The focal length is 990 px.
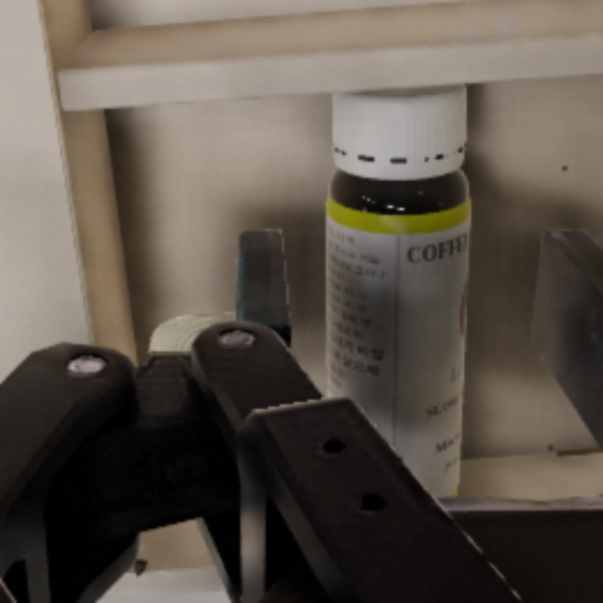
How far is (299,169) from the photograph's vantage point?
17.3 centimetres

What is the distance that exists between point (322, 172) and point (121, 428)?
7.3 cm

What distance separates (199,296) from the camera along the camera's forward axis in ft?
0.598

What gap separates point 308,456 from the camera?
0.094 m

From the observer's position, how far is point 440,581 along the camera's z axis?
80mm

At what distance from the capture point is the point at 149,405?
120mm

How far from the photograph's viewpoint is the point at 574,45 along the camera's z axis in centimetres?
14.2

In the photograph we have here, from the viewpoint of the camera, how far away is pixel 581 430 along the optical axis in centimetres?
20.0

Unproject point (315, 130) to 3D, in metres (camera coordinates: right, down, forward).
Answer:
(0.002, -0.030, 0.171)

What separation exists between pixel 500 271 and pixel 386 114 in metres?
0.049

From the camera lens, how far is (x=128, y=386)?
0.115 m

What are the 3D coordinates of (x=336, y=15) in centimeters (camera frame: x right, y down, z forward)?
(0.6, -4.7, 16.0)

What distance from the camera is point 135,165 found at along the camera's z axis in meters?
0.171

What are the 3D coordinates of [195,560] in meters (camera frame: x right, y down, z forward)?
(-0.019, 0.044, 0.177)
